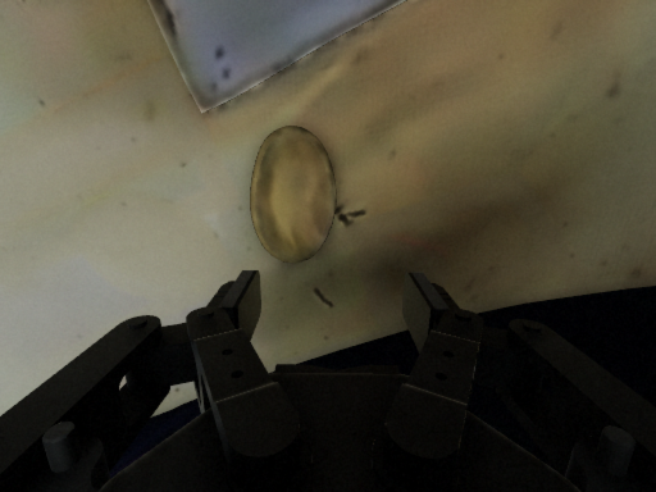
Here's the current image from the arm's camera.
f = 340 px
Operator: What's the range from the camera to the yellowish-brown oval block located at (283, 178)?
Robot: 18 cm
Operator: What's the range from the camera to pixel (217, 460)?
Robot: 6 cm
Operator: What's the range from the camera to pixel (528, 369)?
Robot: 10 cm
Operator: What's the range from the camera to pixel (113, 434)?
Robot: 8 cm
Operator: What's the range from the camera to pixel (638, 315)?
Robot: 21 cm
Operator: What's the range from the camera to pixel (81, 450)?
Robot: 7 cm
